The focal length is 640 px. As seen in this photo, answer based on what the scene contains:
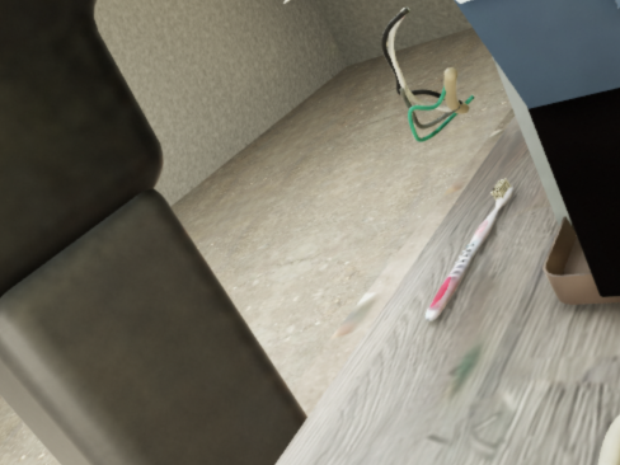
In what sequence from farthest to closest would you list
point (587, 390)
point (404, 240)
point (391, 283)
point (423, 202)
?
point (423, 202), point (404, 240), point (391, 283), point (587, 390)

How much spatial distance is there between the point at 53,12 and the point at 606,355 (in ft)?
1.387

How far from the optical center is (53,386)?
1.530 ft

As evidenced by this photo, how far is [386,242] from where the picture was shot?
2.139m

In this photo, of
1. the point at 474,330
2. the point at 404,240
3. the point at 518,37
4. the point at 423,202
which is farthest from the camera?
the point at 423,202

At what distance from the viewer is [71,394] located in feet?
1.546

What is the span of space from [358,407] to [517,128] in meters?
0.383

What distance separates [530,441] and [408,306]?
168 mm

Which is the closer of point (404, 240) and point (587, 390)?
point (587, 390)

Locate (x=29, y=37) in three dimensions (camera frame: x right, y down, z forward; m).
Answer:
(-0.195, -0.136, 0.448)

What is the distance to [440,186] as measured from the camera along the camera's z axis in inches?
91.43

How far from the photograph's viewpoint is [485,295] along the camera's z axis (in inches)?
17.11

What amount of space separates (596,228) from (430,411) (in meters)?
0.137

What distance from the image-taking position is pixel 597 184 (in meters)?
0.322

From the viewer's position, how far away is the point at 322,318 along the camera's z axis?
1911mm

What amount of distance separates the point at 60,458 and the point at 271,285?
1710 millimetres

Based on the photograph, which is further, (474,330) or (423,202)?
(423,202)

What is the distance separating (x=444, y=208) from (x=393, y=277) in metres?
0.375

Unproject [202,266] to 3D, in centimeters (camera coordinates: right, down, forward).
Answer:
(-9.3, 2.9, 55.8)

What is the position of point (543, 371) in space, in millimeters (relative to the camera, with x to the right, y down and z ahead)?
(128, 76, 348)

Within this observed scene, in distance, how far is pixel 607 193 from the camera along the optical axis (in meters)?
0.322

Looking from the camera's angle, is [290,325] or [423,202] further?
[423,202]

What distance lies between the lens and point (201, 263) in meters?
0.558
